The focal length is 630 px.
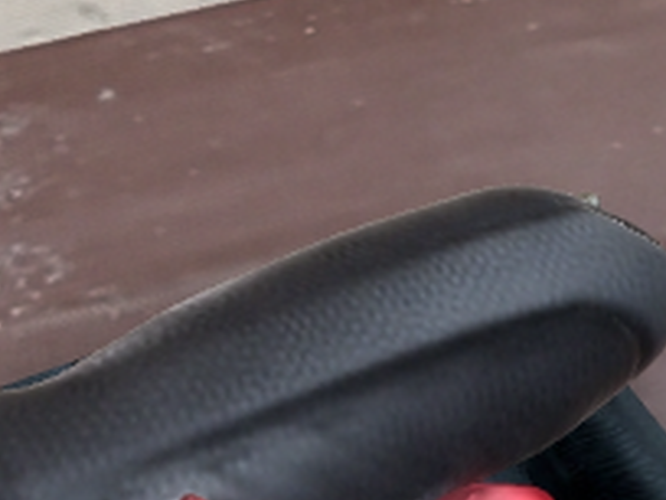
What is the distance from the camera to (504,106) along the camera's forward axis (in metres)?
0.24

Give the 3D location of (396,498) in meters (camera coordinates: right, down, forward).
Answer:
(0.007, 0.036, 0.095)

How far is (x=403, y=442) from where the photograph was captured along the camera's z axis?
0.10 metres

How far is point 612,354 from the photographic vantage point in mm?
116

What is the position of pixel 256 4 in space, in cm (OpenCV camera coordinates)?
(-3.4, -9.0, 24.4)

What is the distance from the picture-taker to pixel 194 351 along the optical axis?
0.09 metres

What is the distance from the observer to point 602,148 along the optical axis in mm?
242

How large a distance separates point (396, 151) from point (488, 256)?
0.368 feet

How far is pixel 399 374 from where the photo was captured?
0.10 m

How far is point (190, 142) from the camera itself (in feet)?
0.66

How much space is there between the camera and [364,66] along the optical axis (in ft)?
0.78

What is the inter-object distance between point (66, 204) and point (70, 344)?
0.154 feet

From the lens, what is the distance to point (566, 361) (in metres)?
0.11

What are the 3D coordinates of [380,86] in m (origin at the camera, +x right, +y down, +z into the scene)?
(0.009, -0.054, 0.235)
